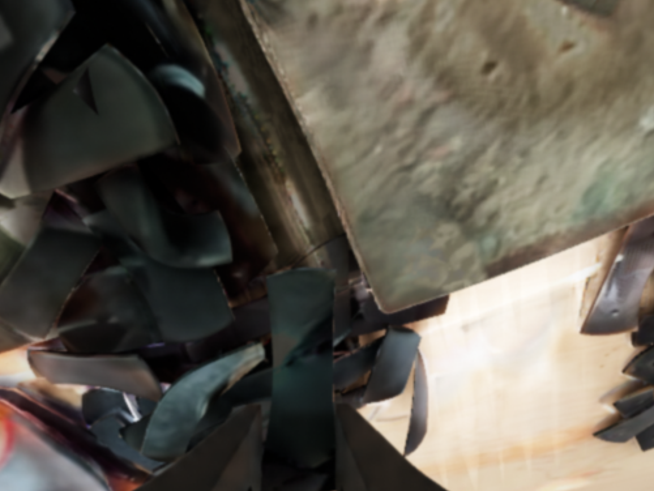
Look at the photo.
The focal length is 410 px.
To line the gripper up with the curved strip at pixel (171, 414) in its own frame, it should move 4.0 centimetres to the left and 2.4 centimetres down.
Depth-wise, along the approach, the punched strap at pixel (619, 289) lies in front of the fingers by 7.3 centimetres.
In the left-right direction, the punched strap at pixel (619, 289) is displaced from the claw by 11.9 centimetres to the right.
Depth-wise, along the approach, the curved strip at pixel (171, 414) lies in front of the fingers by 3.8 centimetres.
